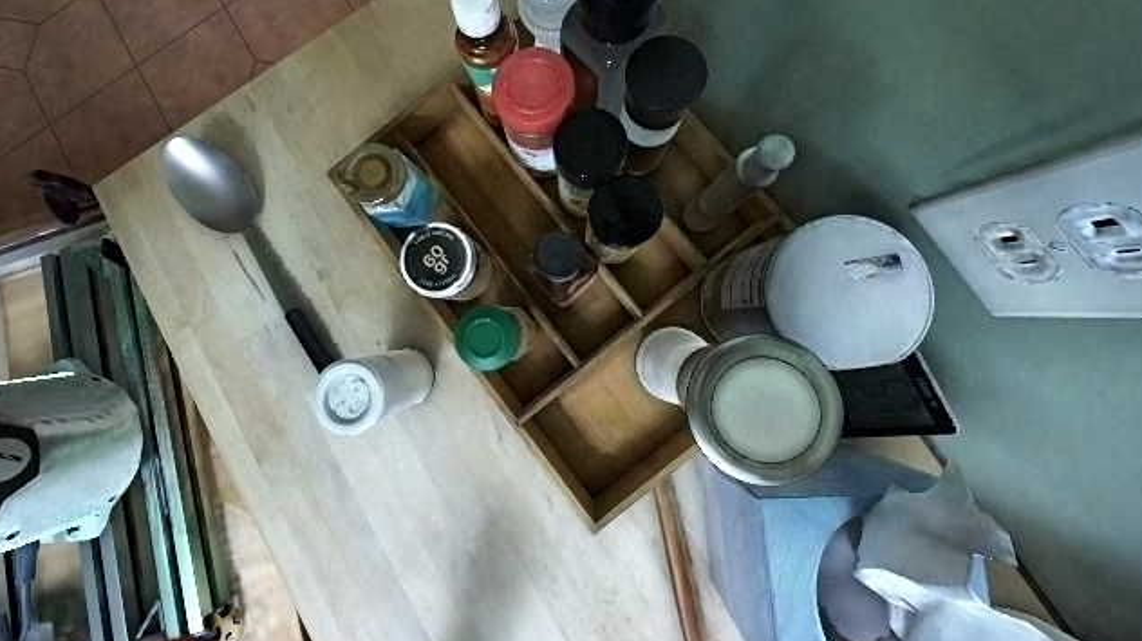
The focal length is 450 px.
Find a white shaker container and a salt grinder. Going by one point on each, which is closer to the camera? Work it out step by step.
White shaker container: at (378, 398), depth ≈ 29.9 cm
Salt grinder: at (649, 371), depth ≈ 34.0 cm
Depths: 29.9 < 34.0
Answer: white shaker container
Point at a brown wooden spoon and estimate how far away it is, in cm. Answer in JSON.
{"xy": [682, 607], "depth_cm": 35.8}
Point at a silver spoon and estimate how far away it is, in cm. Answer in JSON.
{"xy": [221, 188], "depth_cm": 43.7}
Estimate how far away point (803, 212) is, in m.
0.35
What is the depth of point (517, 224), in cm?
40.7
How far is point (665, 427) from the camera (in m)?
0.38
